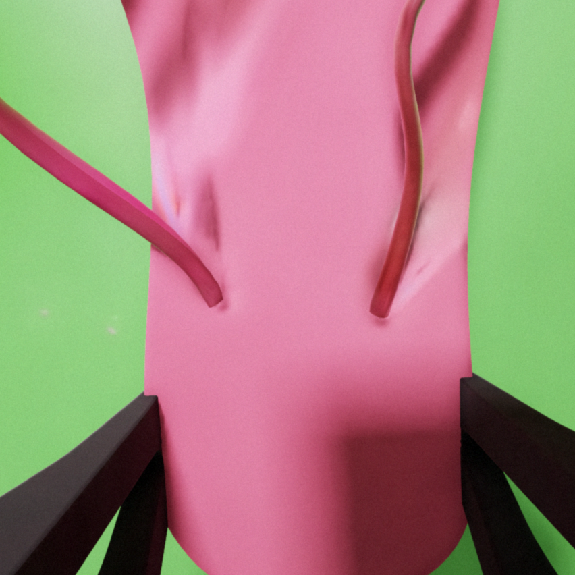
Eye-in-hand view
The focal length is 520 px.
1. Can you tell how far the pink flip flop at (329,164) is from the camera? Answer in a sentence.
I'd say 0.092 m.
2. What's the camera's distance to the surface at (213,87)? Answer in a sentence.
It's about 0.090 m away.
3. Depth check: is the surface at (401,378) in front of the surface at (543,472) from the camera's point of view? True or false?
false
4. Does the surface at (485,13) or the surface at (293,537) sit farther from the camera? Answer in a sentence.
The surface at (293,537) lies farther out.
